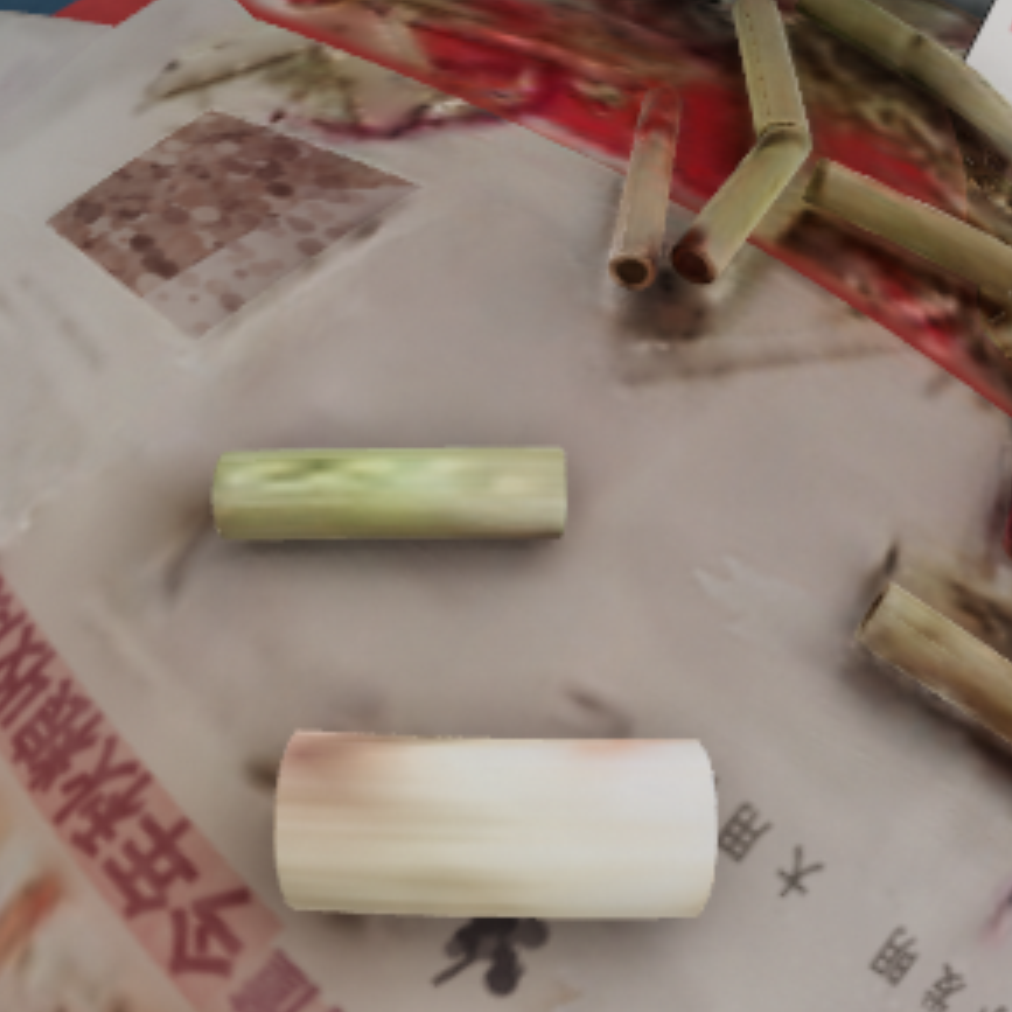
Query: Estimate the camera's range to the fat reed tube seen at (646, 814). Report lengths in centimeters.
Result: 13.2
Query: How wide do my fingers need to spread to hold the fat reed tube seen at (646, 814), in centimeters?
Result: 2.8
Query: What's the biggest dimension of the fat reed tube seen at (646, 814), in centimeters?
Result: 6.7
